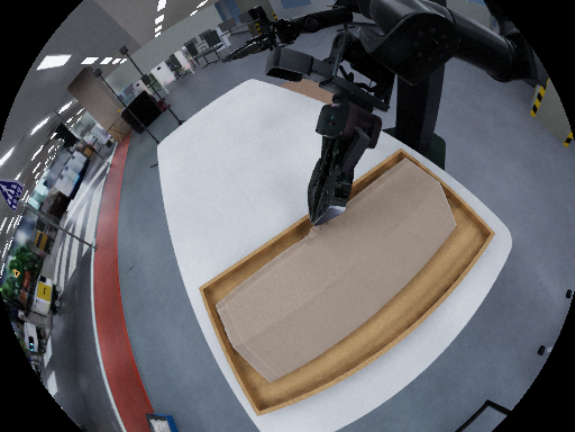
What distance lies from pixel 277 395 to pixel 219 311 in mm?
170

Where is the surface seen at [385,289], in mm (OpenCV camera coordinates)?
(142, 106, 259)

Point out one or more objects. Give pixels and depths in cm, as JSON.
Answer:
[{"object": "wooden tray wall", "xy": [303, 222], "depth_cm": 36.0}, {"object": "brown towel", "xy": [354, 286], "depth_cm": 25.5}]

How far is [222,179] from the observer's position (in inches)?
20.55

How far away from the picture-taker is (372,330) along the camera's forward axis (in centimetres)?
25.2

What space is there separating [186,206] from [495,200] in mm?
1765

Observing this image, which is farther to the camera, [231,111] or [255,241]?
[231,111]

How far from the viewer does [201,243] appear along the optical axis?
1.436 ft

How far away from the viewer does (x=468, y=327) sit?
66.7cm

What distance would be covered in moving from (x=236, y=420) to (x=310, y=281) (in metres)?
1.307

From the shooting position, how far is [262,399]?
0.774 ft

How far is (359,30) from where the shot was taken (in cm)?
17.3

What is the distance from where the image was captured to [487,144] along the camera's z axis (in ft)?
3.516

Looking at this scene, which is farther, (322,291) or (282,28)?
(282,28)

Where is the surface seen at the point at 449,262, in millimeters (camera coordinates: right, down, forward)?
(265, 76, 255)

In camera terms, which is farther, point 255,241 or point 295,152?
point 295,152

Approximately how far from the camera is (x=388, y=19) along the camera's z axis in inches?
5.00

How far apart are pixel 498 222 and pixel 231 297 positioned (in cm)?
51.6
